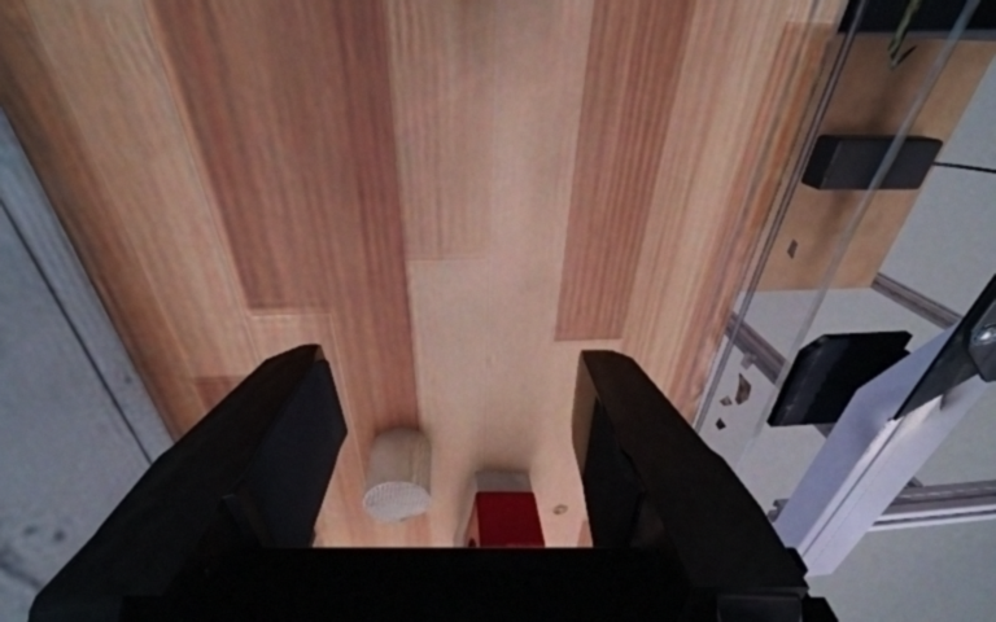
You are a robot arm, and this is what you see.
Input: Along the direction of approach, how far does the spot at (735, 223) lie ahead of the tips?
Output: Around 89 millimetres.
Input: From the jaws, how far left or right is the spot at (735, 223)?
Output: 100 millimetres to the right.
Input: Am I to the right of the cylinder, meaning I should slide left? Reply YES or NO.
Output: YES.
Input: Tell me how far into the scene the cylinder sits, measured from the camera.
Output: Around 181 millimetres.
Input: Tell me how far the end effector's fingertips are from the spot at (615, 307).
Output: Around 106 millimetres.
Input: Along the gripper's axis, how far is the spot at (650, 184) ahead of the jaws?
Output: Around 84 millimetres.
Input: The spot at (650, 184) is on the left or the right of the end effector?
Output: Right.
